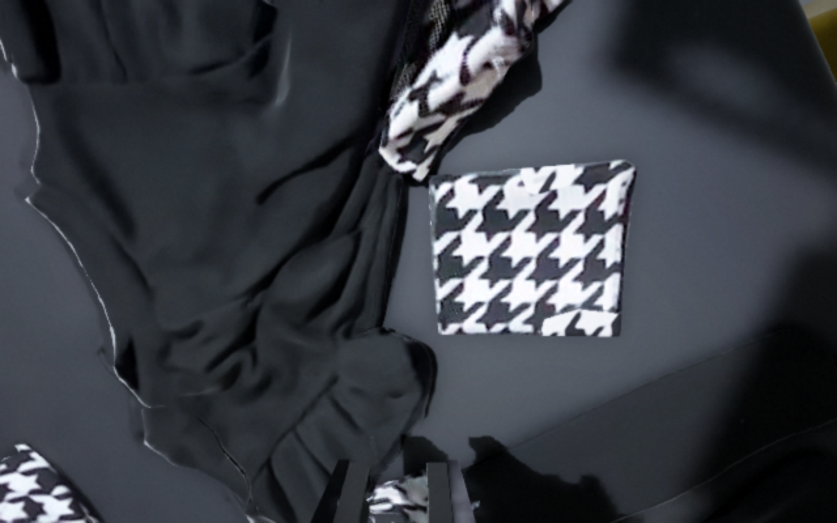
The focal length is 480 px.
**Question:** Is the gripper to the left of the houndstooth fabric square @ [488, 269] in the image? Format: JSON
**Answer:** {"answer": true}

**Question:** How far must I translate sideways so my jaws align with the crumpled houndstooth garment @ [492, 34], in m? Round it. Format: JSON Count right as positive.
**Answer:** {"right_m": 0.04}

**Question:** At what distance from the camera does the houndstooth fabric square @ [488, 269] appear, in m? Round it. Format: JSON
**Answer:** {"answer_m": 0.22}

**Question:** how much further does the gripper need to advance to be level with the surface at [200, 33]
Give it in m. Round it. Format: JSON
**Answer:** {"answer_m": 0.03}

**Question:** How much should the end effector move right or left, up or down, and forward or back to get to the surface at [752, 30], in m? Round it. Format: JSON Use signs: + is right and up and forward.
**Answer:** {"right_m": 0.14, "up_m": 0.18, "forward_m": 0.03}

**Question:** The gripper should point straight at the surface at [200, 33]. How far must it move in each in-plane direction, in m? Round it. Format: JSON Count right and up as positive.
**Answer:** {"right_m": -0.08, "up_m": 0.18}

